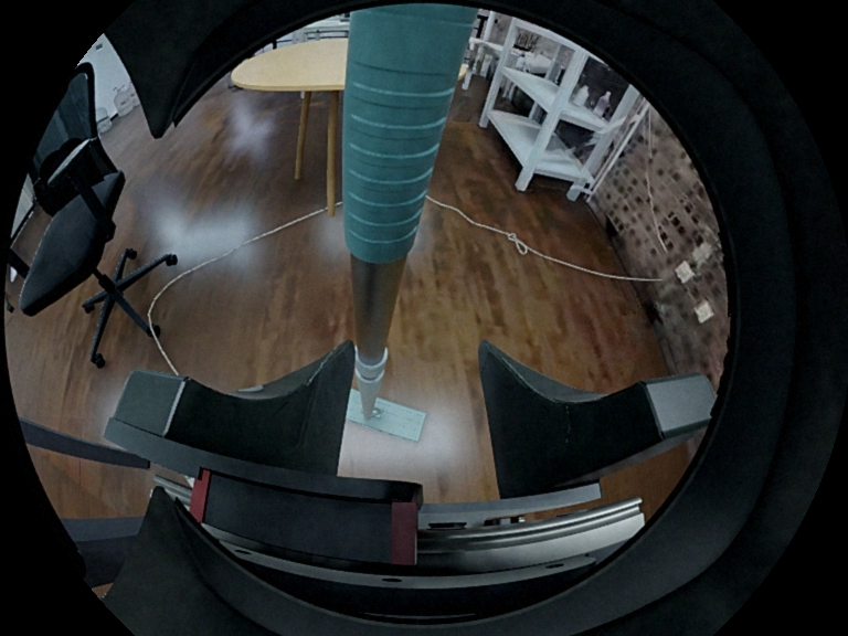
How far does the hand have to reach forward to get level with the surface at x=373, y=325? -> 0.005 m.
Is the gripper currently to the right of the surface at x=373, y=325, so that it must move left? -> Yes.
